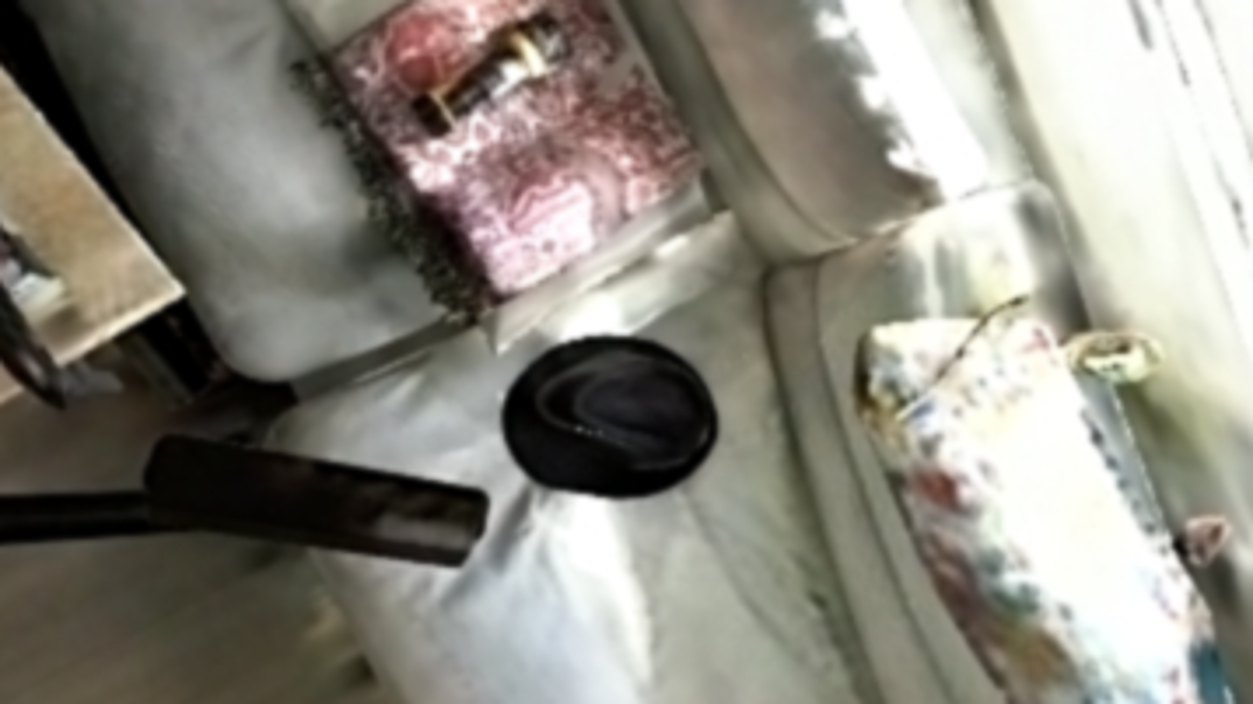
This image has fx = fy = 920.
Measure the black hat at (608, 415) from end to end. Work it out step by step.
Physical size ≈ 28.7 cm
Edges: (504, 398), (716, 434)
Size in pixels = √((716 - 504)² + (434 - 398)²) = 215 px
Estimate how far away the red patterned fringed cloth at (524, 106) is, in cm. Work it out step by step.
Physical size ≈ 37.5 cm
Edges: (368, 206), (626, 43)
Size in pixels = √((626 - 368)² + (206 - 43)²) = 305 px
Depth = focal length × physical size / size in pixels = 920 × 37.5 / 305 = 113.1 cm
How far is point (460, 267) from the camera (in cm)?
101.4
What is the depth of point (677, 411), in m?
1.165
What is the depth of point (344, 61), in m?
1.039
